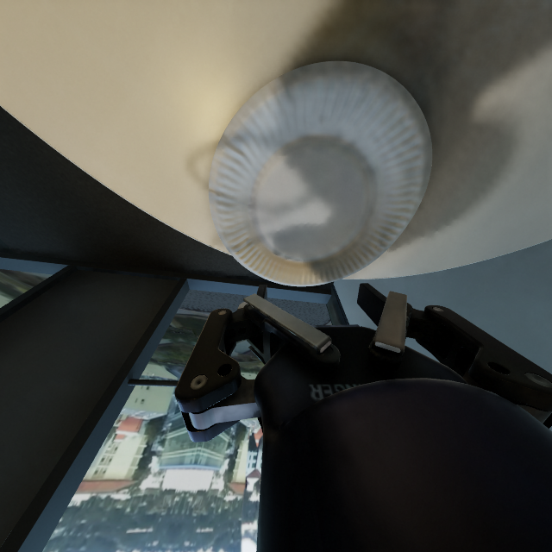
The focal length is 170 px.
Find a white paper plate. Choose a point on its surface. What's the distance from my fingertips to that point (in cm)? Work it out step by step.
Where the fingertips would meet: at (311, 288), depth ≈ 17.1 cm
White paper plate: at (323, 158), depth ≈ 17.2 cm
Forward = object depth − fingertip depth = 17.2 − 17.1 = 0.1 cm
Right of the fingertips ≈ 1.4 cm
Down from the fingertips ≈ -13.2 cm
Total distance = √(forward² + right² + down²) = √(0.1² + 1.4² + (-13.2)²) = 13.3 cm
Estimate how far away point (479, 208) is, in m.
0.208
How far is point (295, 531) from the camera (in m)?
0.028
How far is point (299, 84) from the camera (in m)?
0.129
